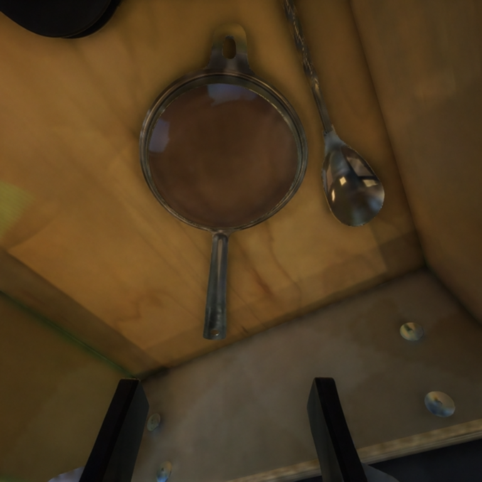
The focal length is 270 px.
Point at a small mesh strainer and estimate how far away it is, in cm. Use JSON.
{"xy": [231, 160], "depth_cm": 11.2}
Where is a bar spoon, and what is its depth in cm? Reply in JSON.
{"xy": [339, 183], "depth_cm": 13.8}
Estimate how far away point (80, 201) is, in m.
0.144
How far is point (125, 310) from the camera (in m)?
0.190
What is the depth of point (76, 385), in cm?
19.2
